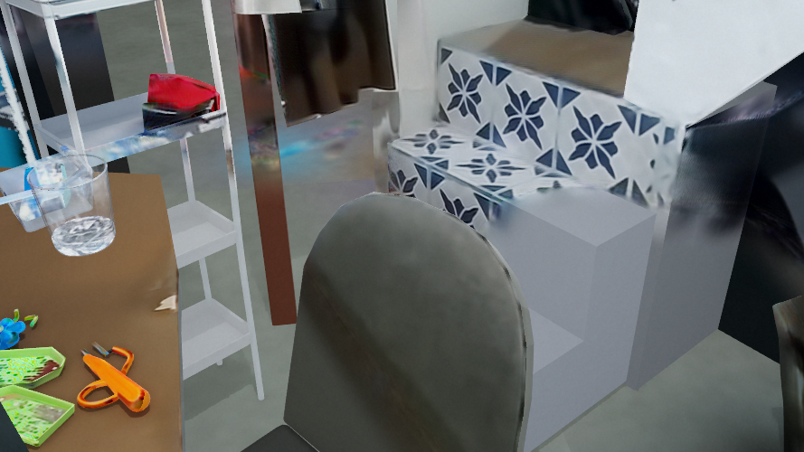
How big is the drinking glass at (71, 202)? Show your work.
Physical size ≈ 12.4 cm
Endpoints: (65, 155), (78, 256)
Size in the image = √((78 - 65)² + (256 - 155)²) = 102 px
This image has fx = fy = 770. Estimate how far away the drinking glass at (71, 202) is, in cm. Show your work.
Distance from the camera = focal length · physical size / size in the image = 770 · 12.4 / 102 = 93.6 cm
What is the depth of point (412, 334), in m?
1.001
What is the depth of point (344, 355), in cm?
108.8
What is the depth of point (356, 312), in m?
1.071
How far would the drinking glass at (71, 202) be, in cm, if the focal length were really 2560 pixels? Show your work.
Distance from the camera = focal length · physical size / size in the image = 2560 · 12.4 / 102 = 311.2 cm
